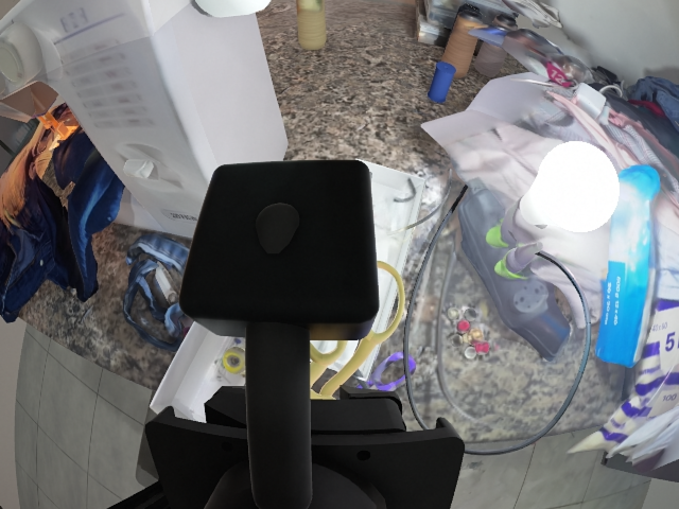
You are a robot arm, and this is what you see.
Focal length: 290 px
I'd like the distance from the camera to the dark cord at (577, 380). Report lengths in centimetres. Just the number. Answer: 14.4
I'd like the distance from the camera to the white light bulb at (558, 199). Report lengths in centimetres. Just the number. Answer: 13.4
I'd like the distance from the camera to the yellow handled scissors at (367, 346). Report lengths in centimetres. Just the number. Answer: 17.9
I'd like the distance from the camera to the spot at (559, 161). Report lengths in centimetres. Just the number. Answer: 13.0
